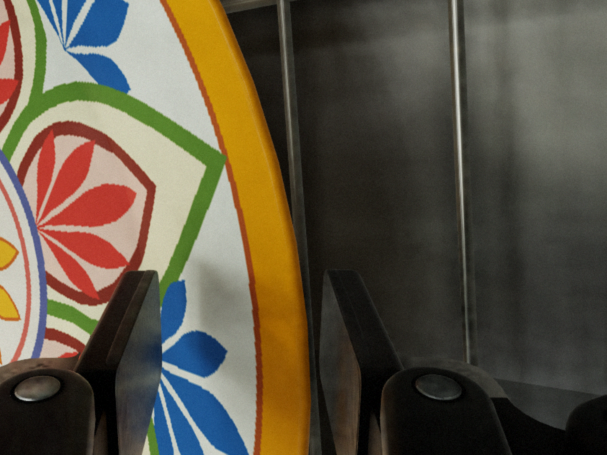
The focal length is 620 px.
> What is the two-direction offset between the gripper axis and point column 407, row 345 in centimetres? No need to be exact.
To line the gripper up with point column 407, row 345, it should move 4 centimetres right and 2 centimetres down.
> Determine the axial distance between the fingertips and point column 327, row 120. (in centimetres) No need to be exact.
Along the tool axis, point column 327, row 120 sits beyond the tool tip by 4 centimetres.
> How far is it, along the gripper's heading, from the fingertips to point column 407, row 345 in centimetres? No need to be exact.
Along the gripper's pointing direction, point column 407, row 345 lies ahead of the fingertips by 3 centimetres.
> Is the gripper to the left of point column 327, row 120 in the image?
Yes
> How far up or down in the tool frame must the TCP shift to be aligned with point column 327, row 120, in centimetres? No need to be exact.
The gripper's vertical error to point column 327, row 120, expressed in its own frame, is 3 centimetres up.
